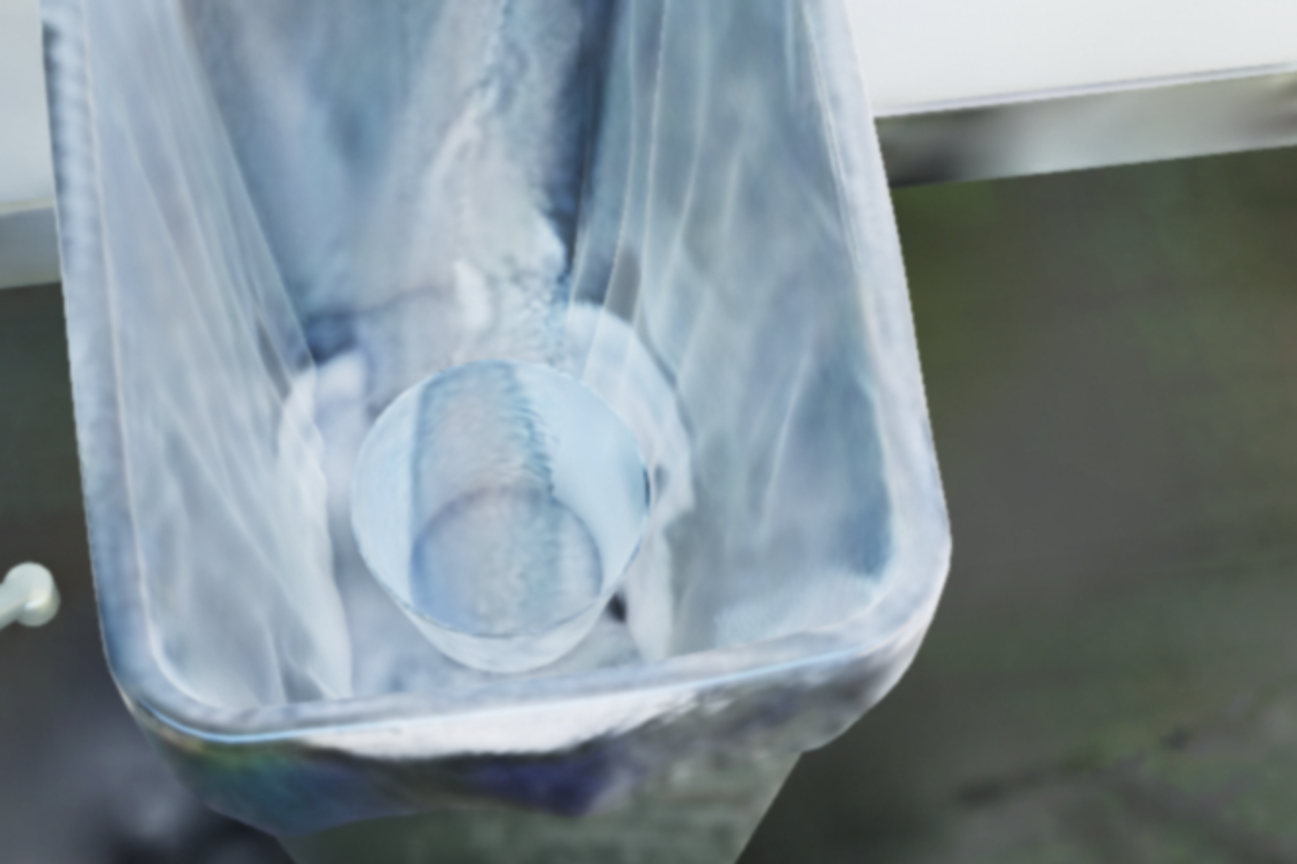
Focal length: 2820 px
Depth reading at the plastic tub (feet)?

5.0

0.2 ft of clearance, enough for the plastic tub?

No.

